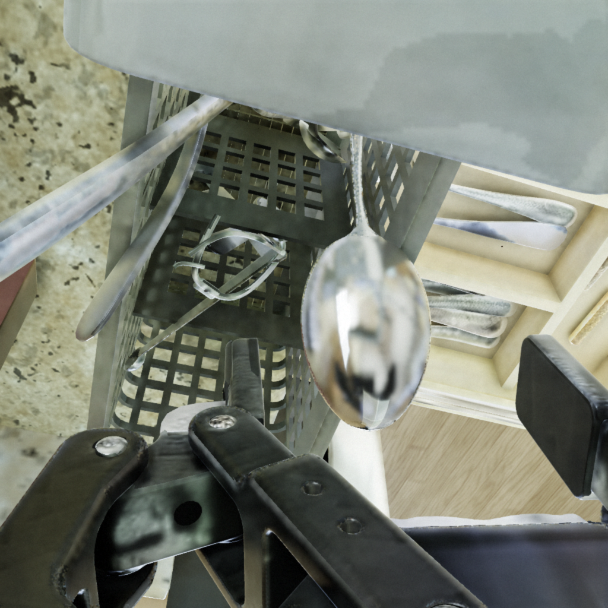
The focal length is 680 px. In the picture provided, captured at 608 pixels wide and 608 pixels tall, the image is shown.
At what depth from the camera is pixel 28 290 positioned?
0.38m

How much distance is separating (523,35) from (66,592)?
9.8cm

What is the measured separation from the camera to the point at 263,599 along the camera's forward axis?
0.10m

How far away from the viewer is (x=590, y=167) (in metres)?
0.11

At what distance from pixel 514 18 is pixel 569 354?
82 mm

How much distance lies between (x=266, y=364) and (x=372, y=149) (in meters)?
0.15

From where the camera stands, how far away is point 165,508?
0.11 meters

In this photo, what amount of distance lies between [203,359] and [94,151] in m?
0.16

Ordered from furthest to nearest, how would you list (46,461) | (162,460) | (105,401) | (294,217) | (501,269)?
(501,269) → (46,461) → (294,217) → (105,401) → (162,460)

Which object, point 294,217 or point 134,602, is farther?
point 294,217

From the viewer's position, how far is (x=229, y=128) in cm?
33.2

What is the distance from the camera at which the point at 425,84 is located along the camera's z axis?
10.2 cm

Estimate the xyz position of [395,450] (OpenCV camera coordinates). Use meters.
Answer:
(0.259, 0.417, 1.942)

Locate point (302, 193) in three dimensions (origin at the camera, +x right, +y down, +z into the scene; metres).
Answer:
(-0.001, -0.049, 0.303)

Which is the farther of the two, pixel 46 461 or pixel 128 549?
pixel 46 461

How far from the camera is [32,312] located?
1.389 ft

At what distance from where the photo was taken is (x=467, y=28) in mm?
97
